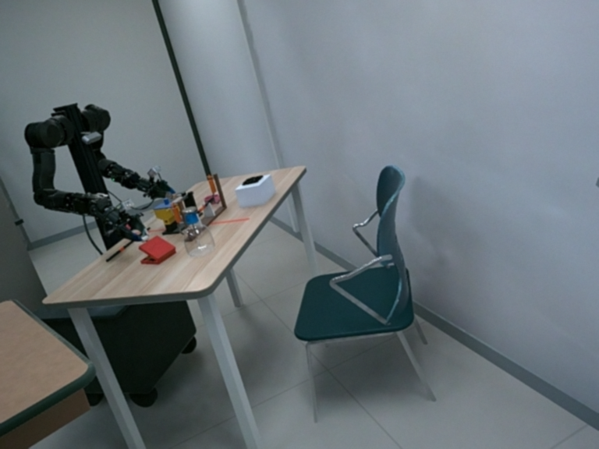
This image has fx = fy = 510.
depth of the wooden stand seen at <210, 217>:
2.02 m
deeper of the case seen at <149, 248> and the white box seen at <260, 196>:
the white box
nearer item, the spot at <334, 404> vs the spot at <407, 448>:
the spot at <407, 448>
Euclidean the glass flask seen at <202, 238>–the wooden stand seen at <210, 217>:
0.37 m
